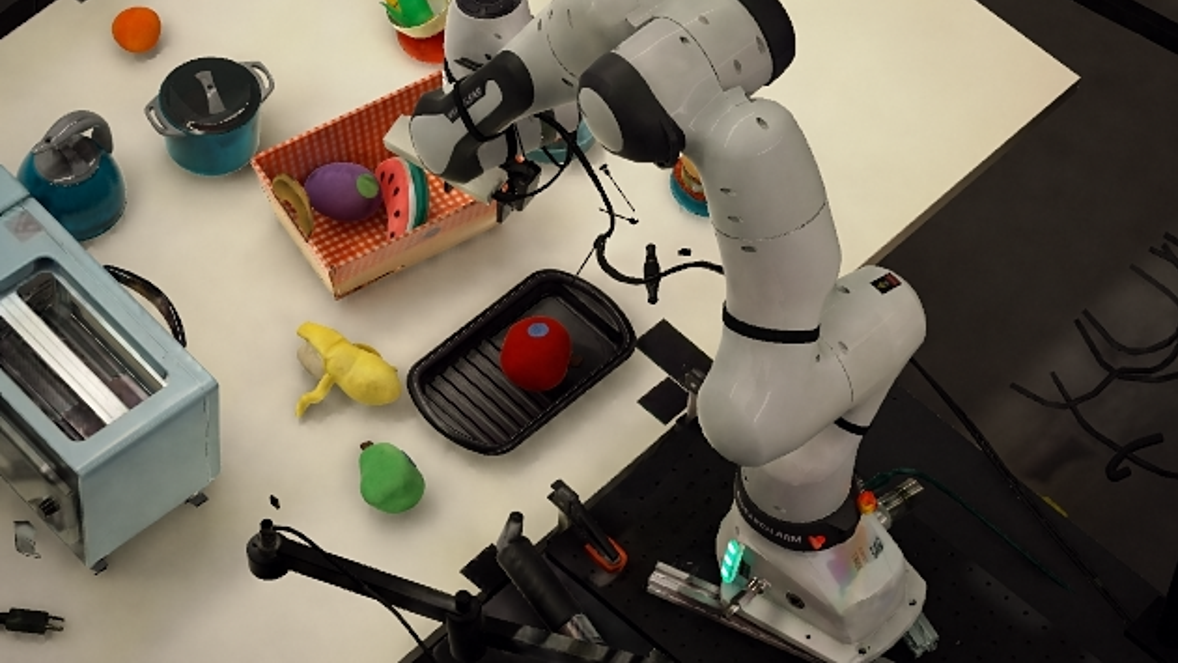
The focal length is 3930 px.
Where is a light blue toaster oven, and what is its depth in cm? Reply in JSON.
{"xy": [124, 475], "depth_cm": 401.9}
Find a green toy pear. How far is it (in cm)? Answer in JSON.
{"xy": [400, 484], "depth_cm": 415.4}
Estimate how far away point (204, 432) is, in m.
4.084
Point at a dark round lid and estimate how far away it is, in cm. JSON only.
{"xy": [226, 101], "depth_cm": 439.9}
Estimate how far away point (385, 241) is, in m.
4.395
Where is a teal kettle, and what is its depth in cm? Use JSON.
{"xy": [103, 200], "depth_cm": 436.0}
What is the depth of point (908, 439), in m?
4.220
